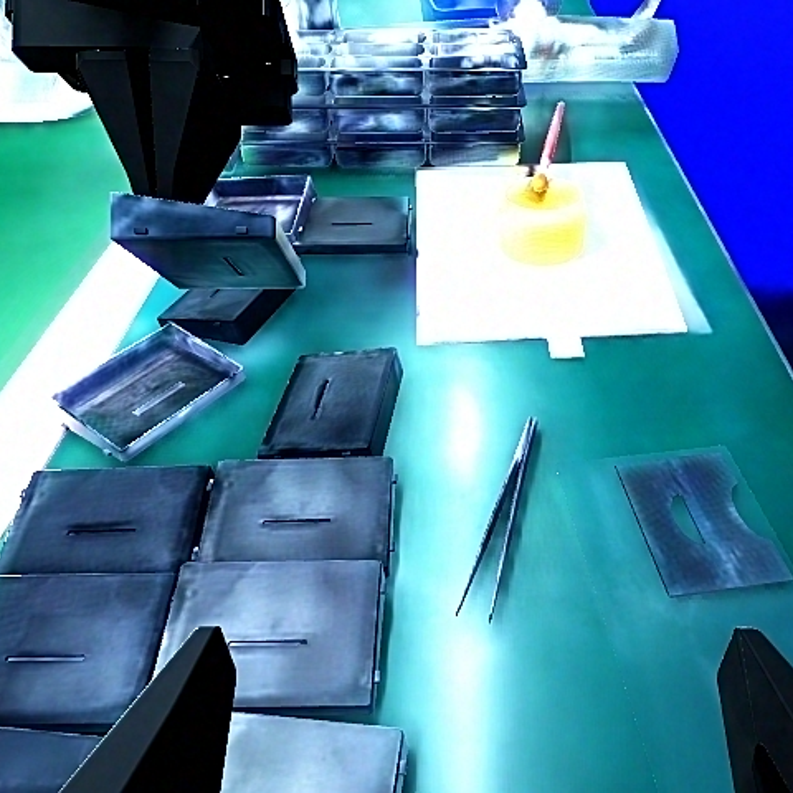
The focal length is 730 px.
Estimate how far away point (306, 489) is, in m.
0.317
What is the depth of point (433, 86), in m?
0.568
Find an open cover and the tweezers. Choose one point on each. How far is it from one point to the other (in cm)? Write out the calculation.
Open cover: at (147, 380), depth ≈ 39.4 cm
Tweezers: at (524, 446), depth ≈ 34.9 cm
Gap in the image plane ≈ 20.2 cm
Depth gap = 39.4 - 34.9 = 4.5 cm
Distance = √(gap in the image plane² + depth gap²) = √(20.2² + 4.5²) = 20.7 cm
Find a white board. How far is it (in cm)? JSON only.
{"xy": [582, 303], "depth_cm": 45.0}
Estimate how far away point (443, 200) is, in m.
0.560
